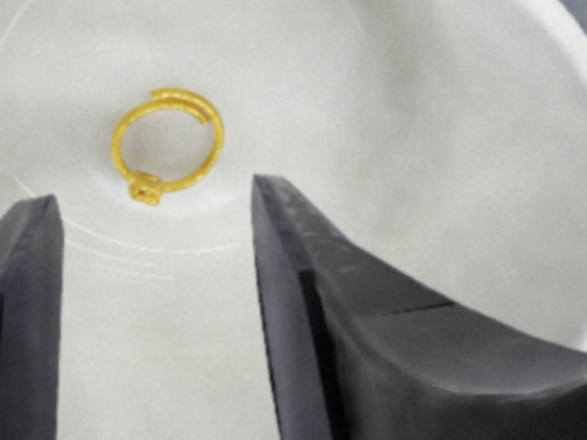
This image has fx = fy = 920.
* **depth at the gold ring seen at [153, 186]:** 178 millimetres
* **the spot at [310, 418] vs the spot at [411, 259] nearer:** The spot at [310, 418]
* **the spot at [393, 417] distance to camera:** 74 millimetres
* **estimated depth of the spot at [353, 158]:** 185 millimetres
* **distance camera to the spot at [347, 87]:** 176 millimetres
* **Euclidean distance the gold ring seen at [153, 186] to the spot at [347, 87]:** 42 millimetres
* **the spot at [33, 362] camera depth:** 117 millimetres
* **3D distance between the spot at [411, 259] and the spot at [43, 211]:** 74 millimetres
